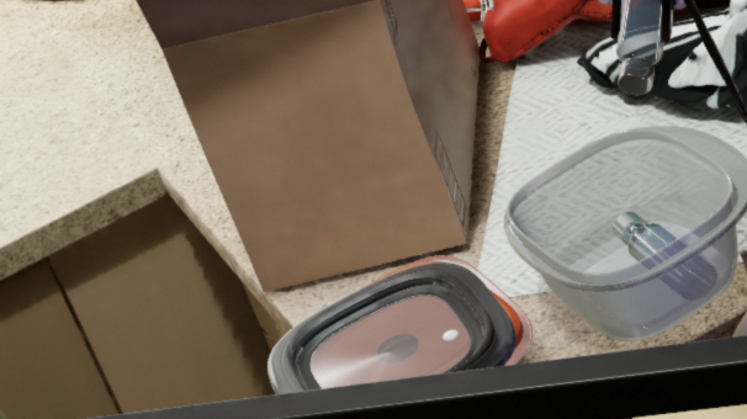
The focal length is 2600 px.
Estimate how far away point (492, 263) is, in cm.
208.9
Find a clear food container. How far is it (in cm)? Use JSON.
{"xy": [603, 282], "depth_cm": 189.1}
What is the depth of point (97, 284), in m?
2.42
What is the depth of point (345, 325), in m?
1.98
